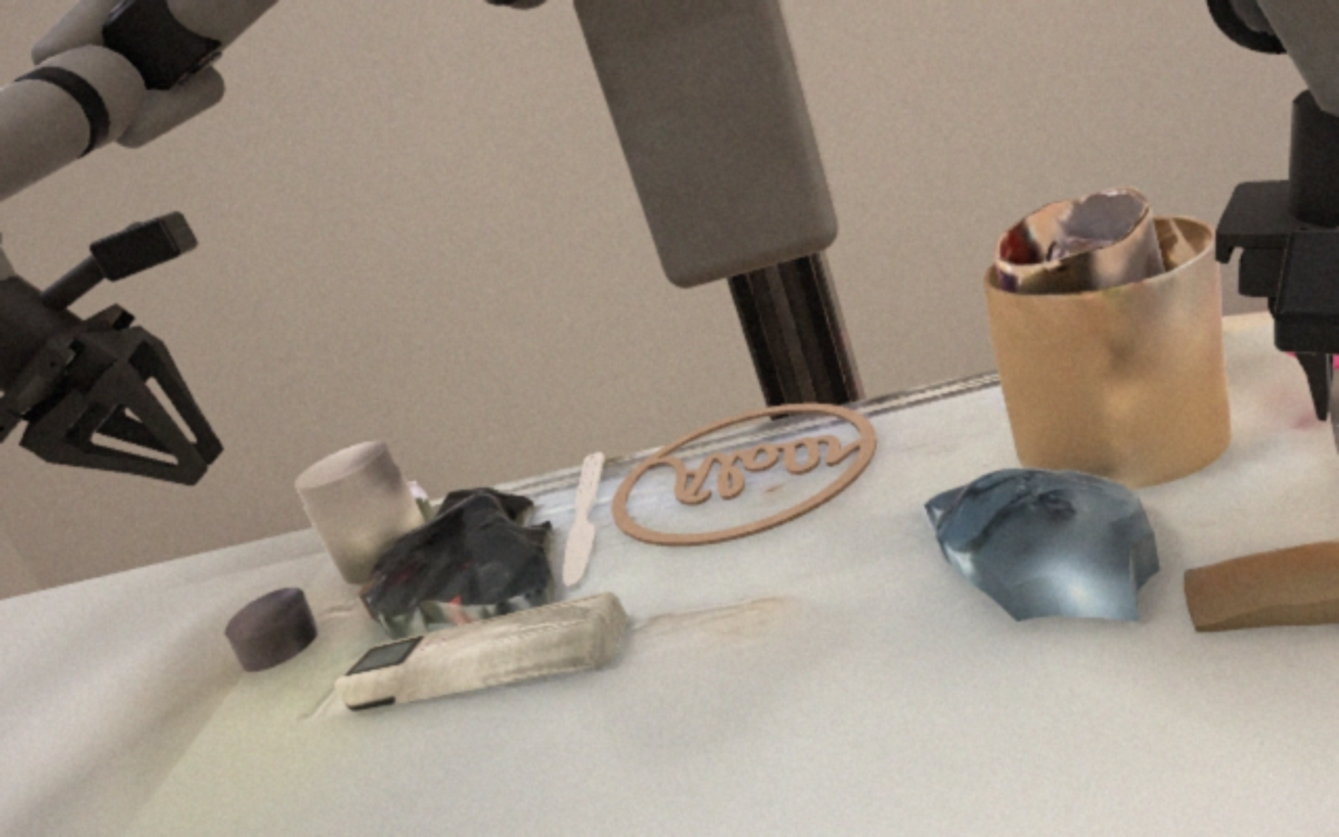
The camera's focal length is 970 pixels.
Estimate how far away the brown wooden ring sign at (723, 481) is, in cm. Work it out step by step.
Physical size ≈ 18.3 cm
Edges: (613, 518), (874, 431)
Size in pixels = √((874 − 613)² + (518 − 431)²) = 275 px
Depth = focal length × physical size ÷ size in pixels = 970 × 18.3 ÷ 275 = 64.5 cm
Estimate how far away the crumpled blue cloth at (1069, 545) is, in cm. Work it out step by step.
Physical size ≈ 9.8 cm
Edges: (937, 545), (1156, 545)
Size in pixels = 1156 − 937 = 219 px
Depth = focal length × physical size ÷ size in pixels = 970 × 9.8 ÷ 219 = 43.4 cm
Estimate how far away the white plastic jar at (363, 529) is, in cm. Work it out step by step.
Physical size ≈ 6.8 cm
Edges: (326, 549), (415, 504)
Size in pixels = √((415 − 326)² + (549 − 504)²) = 100 px
Depth = focal length × physical size ÷ size in pixels = 970 × 6.8 ÷ 100 = 66.0 cm
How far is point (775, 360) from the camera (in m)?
1.063
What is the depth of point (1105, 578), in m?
0.401
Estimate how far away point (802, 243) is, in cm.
87.5
